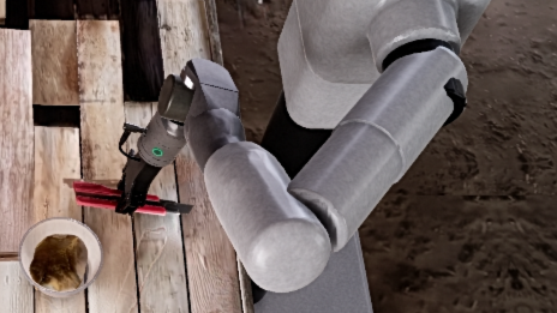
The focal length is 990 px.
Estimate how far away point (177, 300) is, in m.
1.447
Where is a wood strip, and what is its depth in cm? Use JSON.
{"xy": [9, 104], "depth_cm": 157.2}
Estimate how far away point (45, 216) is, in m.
1.494
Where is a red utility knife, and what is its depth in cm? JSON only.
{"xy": [102, 192], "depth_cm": 147.9}
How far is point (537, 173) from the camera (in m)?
2.664
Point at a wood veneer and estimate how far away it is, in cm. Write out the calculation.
Position in the image: (57, 84)
Edge pixels: (31, 63), (77, 61)
Span in pixels = sqrt((77 - 31)**2 + (63 - 61)**2) = 46 px
Real span ~ 7.7 cm
Depth = focal length * real span / span in pixels = 990 * 7.7 / 46 = 165.7 cm
